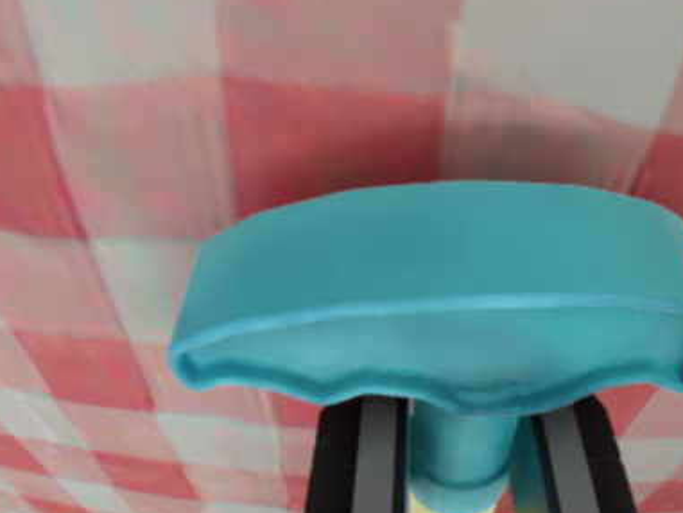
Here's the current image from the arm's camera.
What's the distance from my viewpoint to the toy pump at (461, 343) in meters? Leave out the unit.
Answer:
0.061
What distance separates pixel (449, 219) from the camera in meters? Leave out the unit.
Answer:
0.061
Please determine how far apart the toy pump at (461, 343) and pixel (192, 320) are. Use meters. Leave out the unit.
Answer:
0.030
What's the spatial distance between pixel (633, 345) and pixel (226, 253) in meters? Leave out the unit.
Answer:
0.049
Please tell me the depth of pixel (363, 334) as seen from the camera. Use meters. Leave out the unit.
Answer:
0.061
